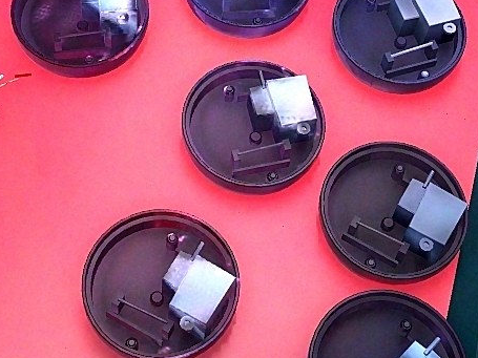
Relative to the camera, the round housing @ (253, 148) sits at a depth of twenty inches.
